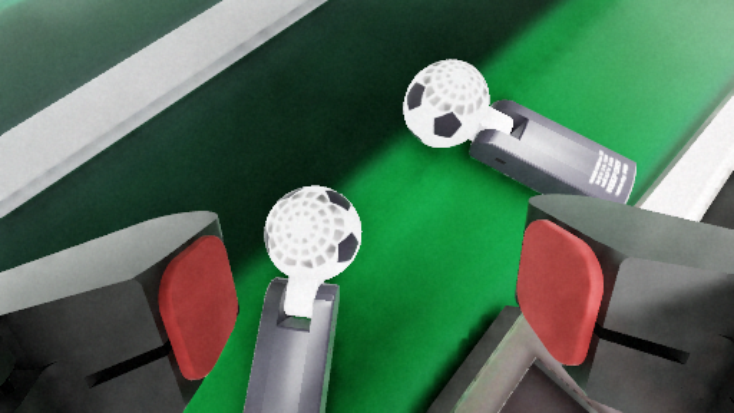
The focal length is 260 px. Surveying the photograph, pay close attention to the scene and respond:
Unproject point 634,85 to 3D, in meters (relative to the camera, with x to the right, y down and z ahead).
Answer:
(0.255, -0.116, 0.243)

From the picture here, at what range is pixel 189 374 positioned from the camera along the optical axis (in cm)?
6.2

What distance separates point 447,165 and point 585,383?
0.602ft

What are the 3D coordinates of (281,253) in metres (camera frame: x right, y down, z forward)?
(-0.050, 0.028, 0.151)

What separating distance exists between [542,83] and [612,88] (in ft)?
0.211

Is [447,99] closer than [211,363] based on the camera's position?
No

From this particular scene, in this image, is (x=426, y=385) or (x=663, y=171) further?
(x=663, y=171)

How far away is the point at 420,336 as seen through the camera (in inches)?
7.28

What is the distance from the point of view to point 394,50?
0.268 meters

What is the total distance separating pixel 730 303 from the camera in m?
0.044

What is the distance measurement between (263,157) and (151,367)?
0.663ft

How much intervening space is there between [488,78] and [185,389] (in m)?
0.304

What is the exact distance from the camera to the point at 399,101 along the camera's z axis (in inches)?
9.77

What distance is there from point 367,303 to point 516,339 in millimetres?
98

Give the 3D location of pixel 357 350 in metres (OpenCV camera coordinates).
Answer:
(-0.007, 0.104, 0.184)

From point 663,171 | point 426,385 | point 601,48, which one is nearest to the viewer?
point 426,385

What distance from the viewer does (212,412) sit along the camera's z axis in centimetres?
17.6

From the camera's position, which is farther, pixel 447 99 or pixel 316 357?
pixel 447 99

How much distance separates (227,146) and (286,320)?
0.169 metres

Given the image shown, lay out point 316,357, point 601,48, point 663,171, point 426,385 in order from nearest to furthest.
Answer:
point 316,357, point 426,385, point 663,171, point 601,48

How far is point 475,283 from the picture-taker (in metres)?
0.195

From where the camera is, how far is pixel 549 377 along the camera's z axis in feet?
0.526

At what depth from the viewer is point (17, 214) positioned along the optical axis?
227mm
